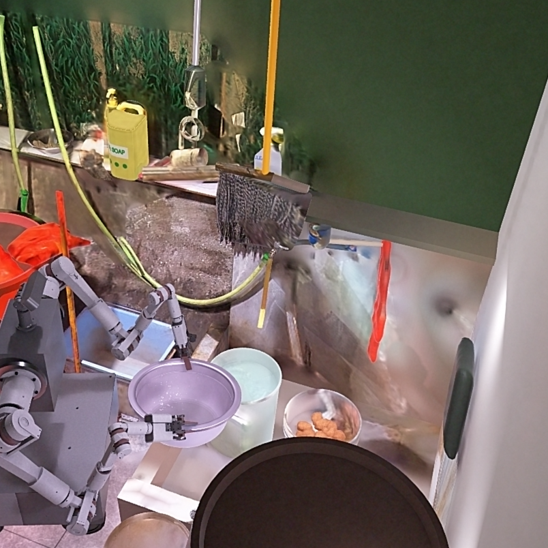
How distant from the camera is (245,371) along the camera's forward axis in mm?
2842

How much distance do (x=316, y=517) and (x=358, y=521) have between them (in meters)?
0.10

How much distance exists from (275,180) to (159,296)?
605 millimetres

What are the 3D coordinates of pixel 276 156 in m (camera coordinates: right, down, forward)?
(0.009, -0.461, 2.681)

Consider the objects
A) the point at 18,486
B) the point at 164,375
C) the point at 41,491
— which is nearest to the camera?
the point at 41,491

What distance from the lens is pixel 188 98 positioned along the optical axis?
8.399 ft

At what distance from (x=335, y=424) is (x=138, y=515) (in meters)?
0.80

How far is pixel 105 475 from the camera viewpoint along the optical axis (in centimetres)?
211.4

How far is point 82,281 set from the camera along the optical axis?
259.5cm

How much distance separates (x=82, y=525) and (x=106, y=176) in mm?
1316

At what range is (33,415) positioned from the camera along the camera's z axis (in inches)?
101.83

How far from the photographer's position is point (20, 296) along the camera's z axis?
6.925ft

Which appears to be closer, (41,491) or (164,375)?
(41,491)

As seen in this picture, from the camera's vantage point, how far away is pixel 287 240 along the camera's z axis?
2.66m

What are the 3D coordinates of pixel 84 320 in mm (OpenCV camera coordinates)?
(-886, 215, 3179)

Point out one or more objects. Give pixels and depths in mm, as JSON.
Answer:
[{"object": "yellow soap jug", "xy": [126, 142], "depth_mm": 2630}]

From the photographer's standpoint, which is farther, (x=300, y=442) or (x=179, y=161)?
(x=179, y=161)

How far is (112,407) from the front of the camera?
269.5cm
